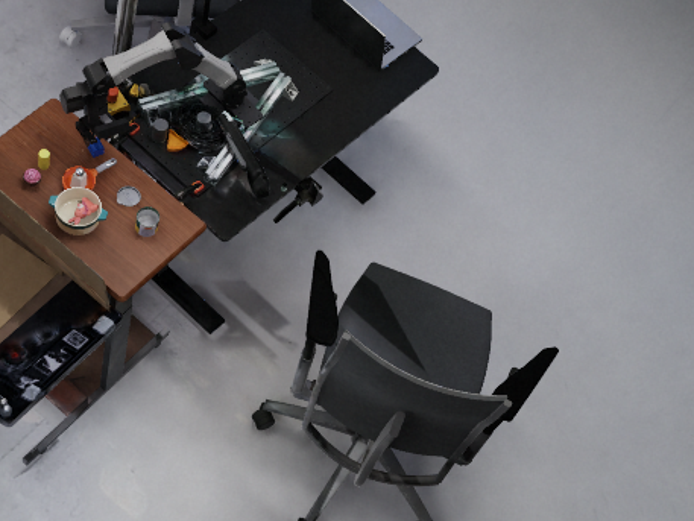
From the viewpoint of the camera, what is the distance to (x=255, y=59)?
13.127 feet

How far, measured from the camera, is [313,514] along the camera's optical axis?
3949 millimetres

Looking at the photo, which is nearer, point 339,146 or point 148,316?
point 339,146

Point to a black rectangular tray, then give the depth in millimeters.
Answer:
(28, 371), 3362 millimeters

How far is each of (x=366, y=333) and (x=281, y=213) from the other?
0.441 meters

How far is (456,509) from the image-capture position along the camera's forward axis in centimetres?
416.8

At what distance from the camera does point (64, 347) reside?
11.216ft

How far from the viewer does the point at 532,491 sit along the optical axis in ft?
13.975

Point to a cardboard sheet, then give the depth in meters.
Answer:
[22,277], 3.549 meters

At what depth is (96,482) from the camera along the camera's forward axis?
395.4 cm

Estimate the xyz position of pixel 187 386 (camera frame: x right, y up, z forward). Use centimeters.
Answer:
(-52.0, -41.1, 417.9)

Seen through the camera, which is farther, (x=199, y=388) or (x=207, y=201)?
(x=199, y=388)

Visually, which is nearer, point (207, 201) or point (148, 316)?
point (207, 201)

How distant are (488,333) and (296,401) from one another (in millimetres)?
712

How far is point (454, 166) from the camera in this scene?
486.2cm

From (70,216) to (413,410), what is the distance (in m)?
1.082

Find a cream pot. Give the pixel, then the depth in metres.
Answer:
(85,227), 3.473 metres

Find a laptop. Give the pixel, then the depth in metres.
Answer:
[348,15], 3.982 metres

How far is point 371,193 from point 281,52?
2.640ft

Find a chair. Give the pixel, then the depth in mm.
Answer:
[404,334], 3871 mm

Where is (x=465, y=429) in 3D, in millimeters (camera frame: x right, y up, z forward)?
(320, -456, 3479)

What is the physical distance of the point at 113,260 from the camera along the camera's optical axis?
349.9cm
